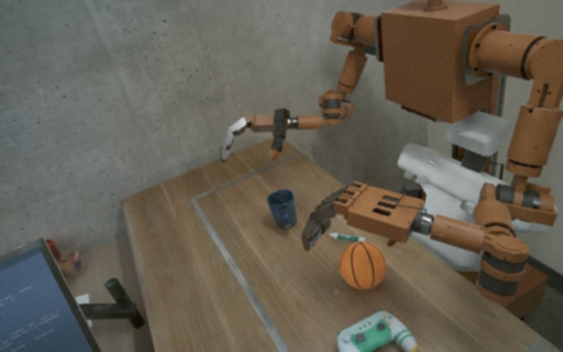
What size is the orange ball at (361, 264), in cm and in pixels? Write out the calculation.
Real size ~ 11.3 cm
Edge pixels: (345, 248), (379, 282)
Size in pixels = sqrt((379 - 345)**2 + (282 - 248)**2) = 48 px
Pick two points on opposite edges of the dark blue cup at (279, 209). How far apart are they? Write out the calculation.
Real size ~ 7.8 cm
Edge pixels: (270, 212), (295, 206)
Size in pixels = sqrt((295 - 270)**2 + (212 - 206)**2) = 26 px
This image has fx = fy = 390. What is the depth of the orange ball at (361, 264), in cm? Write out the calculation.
Distance = focal length * real size / size in pixels = 390 * 11.3 / 48 = 91.8 cm
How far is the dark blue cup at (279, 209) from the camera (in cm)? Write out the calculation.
Distance = focal length * real size / size in pixels = 390 * 7.8 / 26 = 117.0 cm
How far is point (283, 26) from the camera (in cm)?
160.9
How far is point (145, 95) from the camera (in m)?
1.486
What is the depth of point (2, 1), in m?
1.194
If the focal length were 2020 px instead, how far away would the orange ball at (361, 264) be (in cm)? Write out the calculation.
Distance = focal length * real size / size in pixels = 2020 * 11.3 / 48 = 475.5 cm
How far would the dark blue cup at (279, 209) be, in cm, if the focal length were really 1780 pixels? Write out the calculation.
Distance = focal length * real size / size in pixels = 1780 * 7.8 / 26 = 534.0 cm
